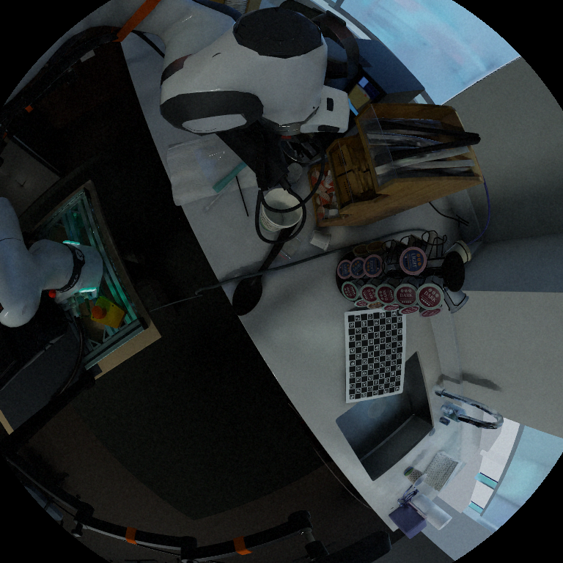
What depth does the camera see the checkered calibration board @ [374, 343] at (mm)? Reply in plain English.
Roughly 626mm.

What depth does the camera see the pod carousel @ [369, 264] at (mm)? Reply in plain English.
Roughly 467mm.

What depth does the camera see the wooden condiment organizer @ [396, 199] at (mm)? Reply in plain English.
Roughly 392mm.

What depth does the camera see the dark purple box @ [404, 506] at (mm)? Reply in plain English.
Roughly 752mm.

